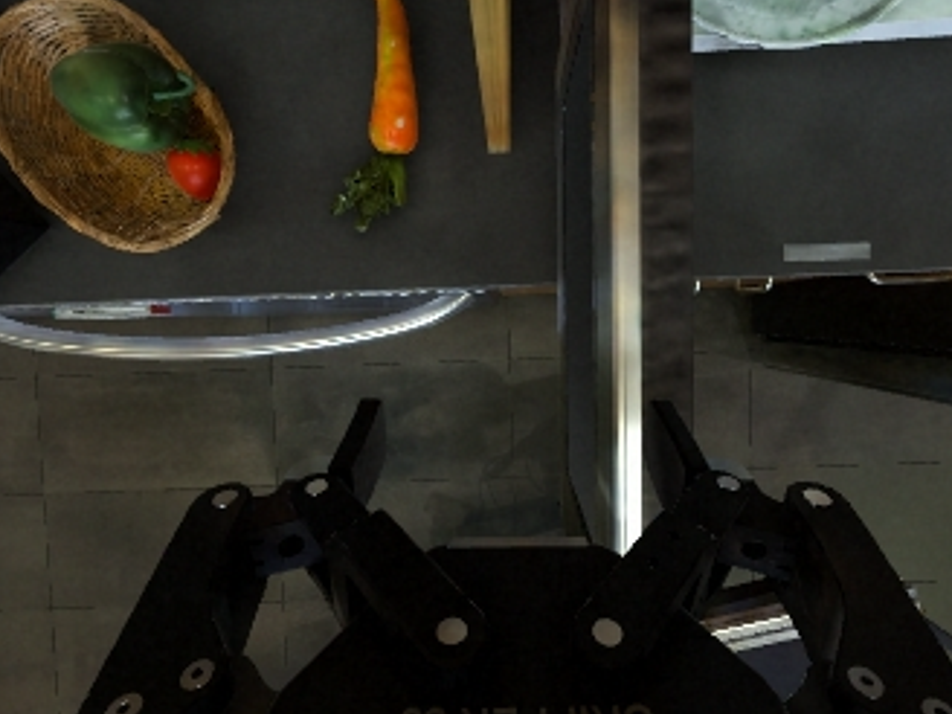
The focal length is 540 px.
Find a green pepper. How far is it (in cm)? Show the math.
Pixel: (117, 94)
Edge pixels: (101, 138), (147, 46)
Span in pixels = √((147 − 101)² + (138 − 46)²) = 103 px
True span ≈ 8.0 cm
Depth = focal length × true span / span in pixels = 540 × 8.0 / 103 = 41.9 cm
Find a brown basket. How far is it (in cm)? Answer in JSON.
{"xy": [88, 152], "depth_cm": 47.6}
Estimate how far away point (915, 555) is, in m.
1.35
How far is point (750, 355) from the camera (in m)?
1.34
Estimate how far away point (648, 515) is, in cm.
21.0
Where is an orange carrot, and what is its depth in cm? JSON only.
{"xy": [396, 111], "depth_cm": 44.0}
